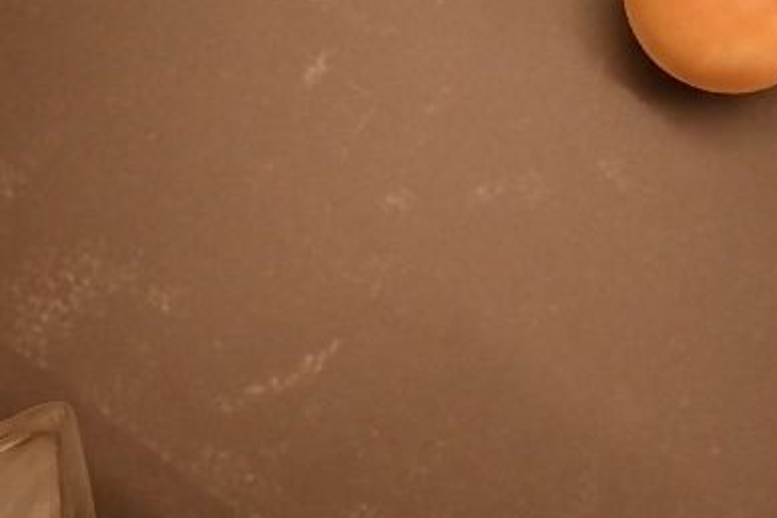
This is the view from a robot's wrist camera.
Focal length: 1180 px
Before grasping the surface at (643, 31), what lateral and vertical alignment move is needed in inches? Just the number. Count left and up as positive. (-1.3, 1.3)
Need to align with the surface at (21, 149): what's my horizontal and vertical correction in inches? Just the number. Use signs: + is left and up. (4.9, 0.0)
Does the direction the gripper faces take it within 1.9 inches of the surface at (103, 292)? No.
Looking at this photo, what's the depth of the surface at (21, 149) in inches? Just the number. 11.9
Tell me how much farther the gripper must advance to line up with the surface at (103, 292). Use inches. Just the number. 4.4
